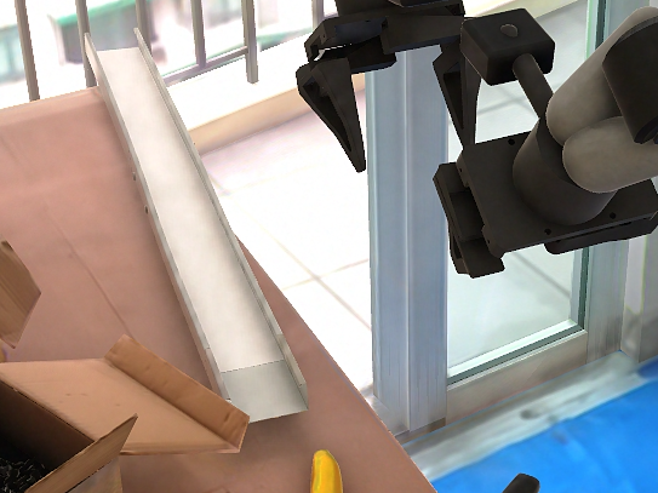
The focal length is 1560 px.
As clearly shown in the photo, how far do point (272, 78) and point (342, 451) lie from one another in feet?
6.507

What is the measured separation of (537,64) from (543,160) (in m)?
0.081

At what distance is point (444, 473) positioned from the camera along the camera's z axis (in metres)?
1.969

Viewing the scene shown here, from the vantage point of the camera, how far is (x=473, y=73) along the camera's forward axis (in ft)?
3.528

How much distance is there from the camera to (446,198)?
88.7cm

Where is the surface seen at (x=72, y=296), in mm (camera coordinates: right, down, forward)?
(-177, 34, 1072)

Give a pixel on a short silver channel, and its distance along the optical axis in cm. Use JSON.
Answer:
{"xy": [272, 383], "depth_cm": 95.0}

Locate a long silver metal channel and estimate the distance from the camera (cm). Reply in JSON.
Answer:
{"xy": [164, 165], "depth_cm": 122.0}

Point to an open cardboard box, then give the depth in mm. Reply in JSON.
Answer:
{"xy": [165, 416], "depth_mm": 876}

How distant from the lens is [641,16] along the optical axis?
31.41 inches

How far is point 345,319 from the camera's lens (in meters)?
2.323

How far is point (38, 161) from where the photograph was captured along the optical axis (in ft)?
4.101

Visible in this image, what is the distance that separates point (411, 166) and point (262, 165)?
94.0 centimetres

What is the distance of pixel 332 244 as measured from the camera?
8.188 feet

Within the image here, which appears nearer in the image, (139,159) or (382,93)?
(139,159)

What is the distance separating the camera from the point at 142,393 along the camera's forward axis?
2.951 ft

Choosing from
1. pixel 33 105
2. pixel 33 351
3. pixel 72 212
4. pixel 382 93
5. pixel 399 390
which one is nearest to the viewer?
pixel 33 351

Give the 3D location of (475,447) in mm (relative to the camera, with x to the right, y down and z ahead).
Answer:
(188, 258, 2007)

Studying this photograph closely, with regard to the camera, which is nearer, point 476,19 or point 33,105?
point 476,19

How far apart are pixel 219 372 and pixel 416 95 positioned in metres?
0.874
